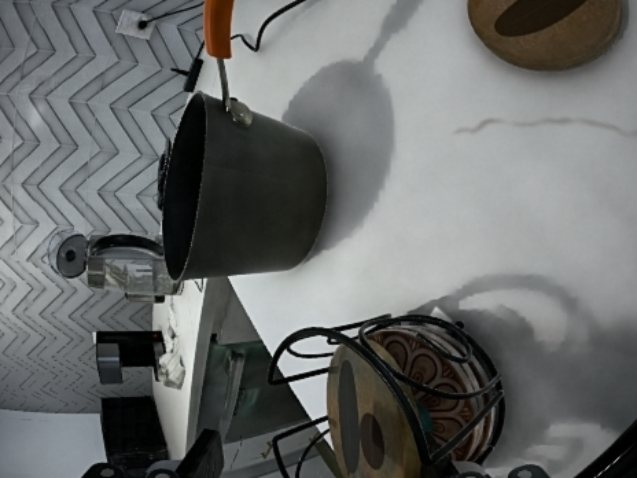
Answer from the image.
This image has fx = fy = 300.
Prompt: In a straight line, how far is the wire coaster basket located at (284, 345) from the fingertips? Use a full sentence.
Response: The wire coaster basket located at (284, 345) is located 5.1 cm from the end effector's fingertips.

Prompt: Say whether the arm needs to shift left or right to align with the dark saucepan located at (275, 214). Use a full sentence.
Response: To center on the dark saucepan located at (275, 214), the arm must translate left.

Prompt: Question for the scene: gripper goes 20 cm ahead in its facing direction — is the dark saucepan located at (275, 214) still beyond it? Answer yes or no.
Response: No

Prompt: vertical offset, wrist-cam image, gripper line to the dark saucepan located at (275, 214)
Use a full sentence.
Response: The up/down move of the end effector in its own frame that lines it up with the dark saucepan located at (275, 214) is 12.2 cm up.

